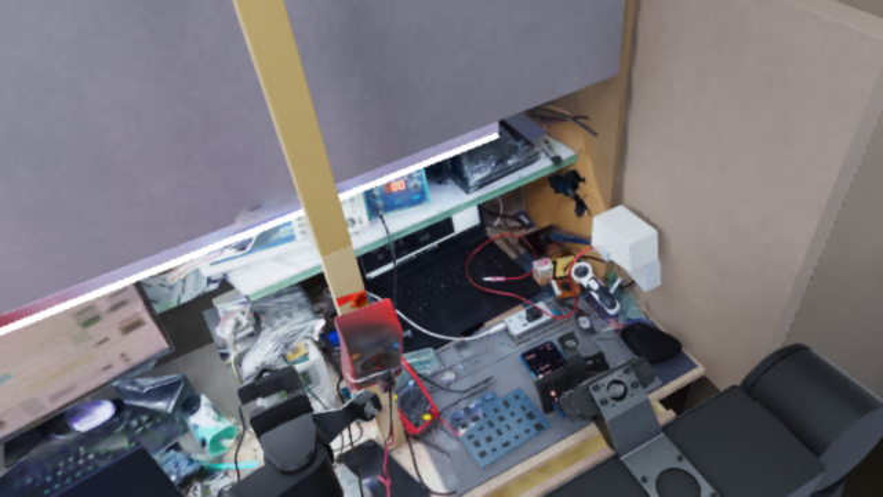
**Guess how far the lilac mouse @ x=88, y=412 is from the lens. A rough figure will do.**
~1.3 metres

